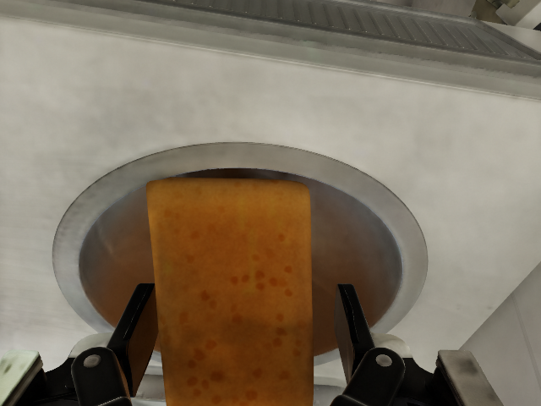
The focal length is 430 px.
How far forward must the end effector still travel before its fingertips come level with the spot at (426, 261)? Answer in a sentence.
It's 0.9 cm.
lateral delta fingertips to the spot at (341, 198)
Answer in a sentence.
It's 4.5 cm to the right.
For alignment with the spot at (284, 8), how much vertical motion in the tool frame does the gripper need? Answer in a sentence.
Offset is 10.7 cm up.
